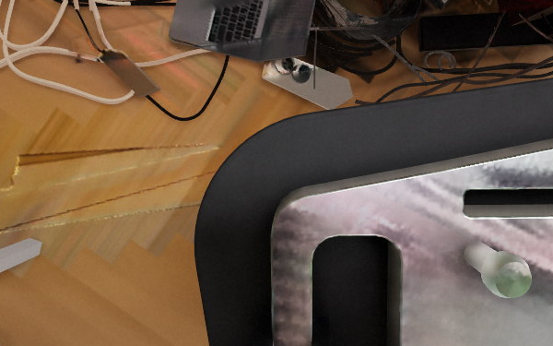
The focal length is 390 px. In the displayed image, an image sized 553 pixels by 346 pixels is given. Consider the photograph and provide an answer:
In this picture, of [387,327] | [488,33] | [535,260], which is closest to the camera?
[535,260]

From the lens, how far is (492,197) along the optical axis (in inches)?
5.77

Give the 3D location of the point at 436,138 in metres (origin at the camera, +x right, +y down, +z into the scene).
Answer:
(0.061, -0.013, 0.145)

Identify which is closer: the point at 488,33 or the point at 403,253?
the point at 403,253

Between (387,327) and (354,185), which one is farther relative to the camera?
(387,327)

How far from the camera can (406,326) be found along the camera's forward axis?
0.434 ft

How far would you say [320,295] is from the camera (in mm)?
154

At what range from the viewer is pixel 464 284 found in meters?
0.130

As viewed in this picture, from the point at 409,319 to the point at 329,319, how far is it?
0.102ft

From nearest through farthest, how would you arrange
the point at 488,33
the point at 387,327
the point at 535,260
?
1. the point at 535,260
2. the point at 387,327
3. the point at 488,33

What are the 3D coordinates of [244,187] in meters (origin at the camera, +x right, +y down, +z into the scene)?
(-0.012, 0.006, 0.151)

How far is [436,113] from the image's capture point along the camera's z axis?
0.144 meters

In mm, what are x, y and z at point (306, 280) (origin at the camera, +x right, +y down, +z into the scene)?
(10, 36, 132)

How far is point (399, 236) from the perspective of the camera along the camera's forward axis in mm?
129

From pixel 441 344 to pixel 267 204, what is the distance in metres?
0.079

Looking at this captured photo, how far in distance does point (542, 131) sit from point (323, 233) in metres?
0.094

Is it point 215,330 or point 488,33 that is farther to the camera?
point 488,33

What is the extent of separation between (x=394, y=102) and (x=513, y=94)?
45 mm

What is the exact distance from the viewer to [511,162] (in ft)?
0.406

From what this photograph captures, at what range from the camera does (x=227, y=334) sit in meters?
0.158

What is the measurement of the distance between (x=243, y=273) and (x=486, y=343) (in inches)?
3.55

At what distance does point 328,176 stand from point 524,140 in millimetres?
77

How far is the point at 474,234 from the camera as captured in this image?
0.127 meters
